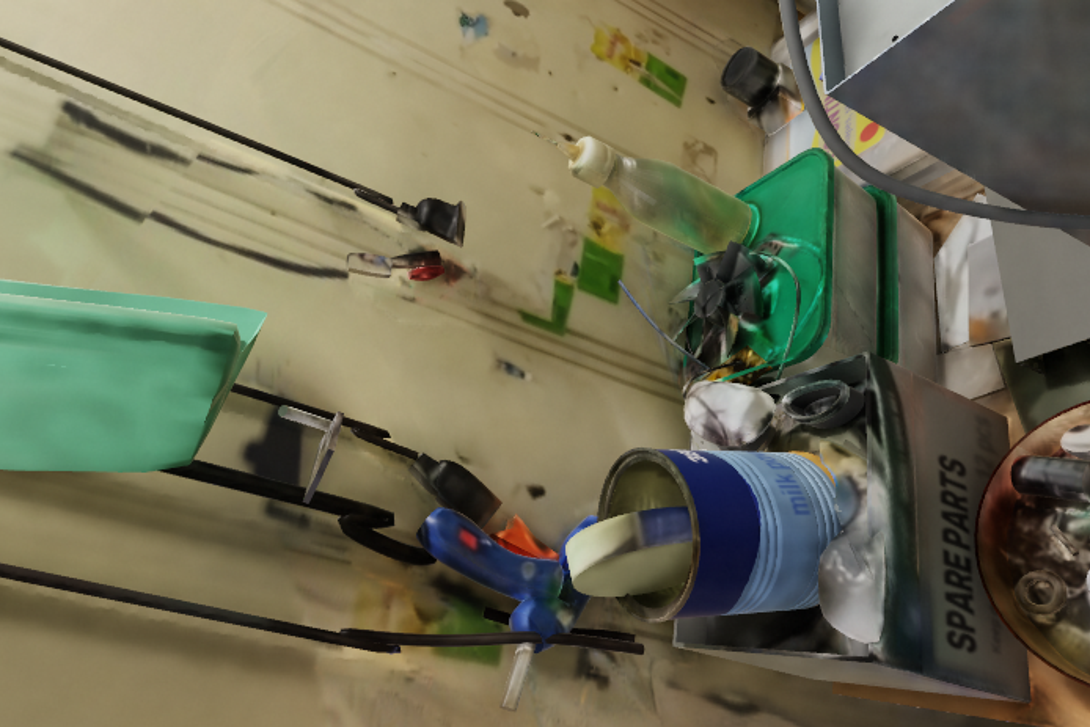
Can you estimate how long the dark grey collar at (x=845, y=405) is, in cm? Roughly is fine. -> It's 6 cm long.
Tell me if the dark grey collar at (x=845, y=405) would slide into a 6.5 cm opening without touching the sides. Return a boolean. -> True
From the black fan blade at (x=723, y=278), how far is the small ring at (x=1023, y=586), in cm? Roughly is fine. -> Looks like 29 cm.
Estimate how far from the lens the small ring at (x=1023, y=586) is. [cm] Roughly is fine. -> It's about 44 cm away.
